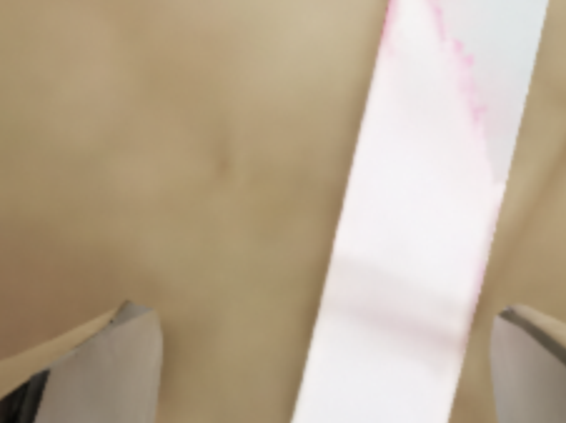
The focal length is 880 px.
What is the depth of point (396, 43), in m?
0.186
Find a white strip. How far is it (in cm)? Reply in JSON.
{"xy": [359, 354], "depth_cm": 18.9}
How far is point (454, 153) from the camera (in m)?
0.187
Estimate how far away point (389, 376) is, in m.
0.189
